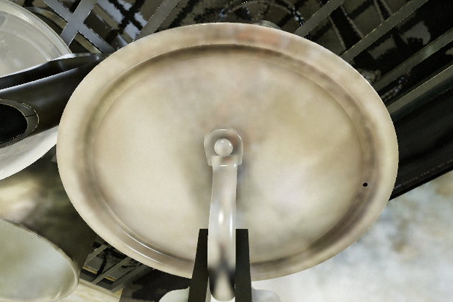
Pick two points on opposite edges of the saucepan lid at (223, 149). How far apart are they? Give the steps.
Real size: about 18.4 cm
Endpoints: (82, 79), (372, 224)
Apparent size = sqrt((372 - 82)^2 + (224 - 79)^2) = 324 px
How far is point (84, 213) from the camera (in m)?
0.14
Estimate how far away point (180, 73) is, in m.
0.10
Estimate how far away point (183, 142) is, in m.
0.11
